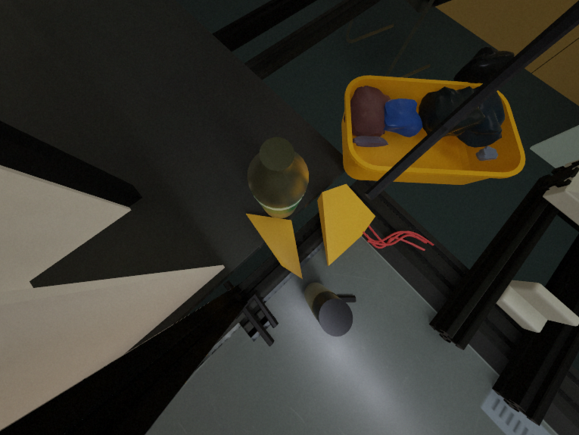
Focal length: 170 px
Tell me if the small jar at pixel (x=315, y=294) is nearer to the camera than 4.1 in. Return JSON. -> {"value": false}
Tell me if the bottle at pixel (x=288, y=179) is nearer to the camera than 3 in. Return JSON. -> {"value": false}
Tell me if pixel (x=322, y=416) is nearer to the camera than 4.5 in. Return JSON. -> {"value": false}
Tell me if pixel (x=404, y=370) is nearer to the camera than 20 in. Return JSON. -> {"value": true}
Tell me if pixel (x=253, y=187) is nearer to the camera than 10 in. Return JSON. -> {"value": true}
